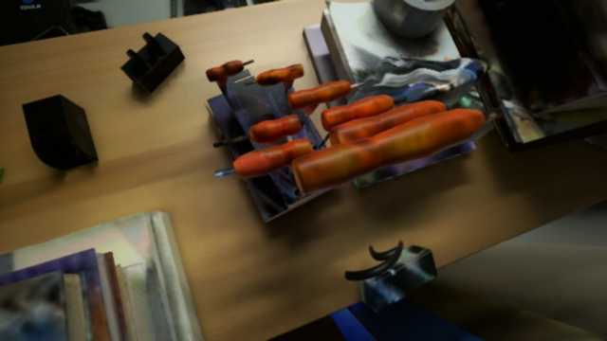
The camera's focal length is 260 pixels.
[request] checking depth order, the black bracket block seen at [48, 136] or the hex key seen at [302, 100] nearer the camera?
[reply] Going with the hex key.
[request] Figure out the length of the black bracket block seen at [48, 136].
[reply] Roughly 9.4 centimetres at its longest.
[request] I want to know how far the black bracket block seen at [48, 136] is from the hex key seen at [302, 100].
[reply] 32.3 centimetres
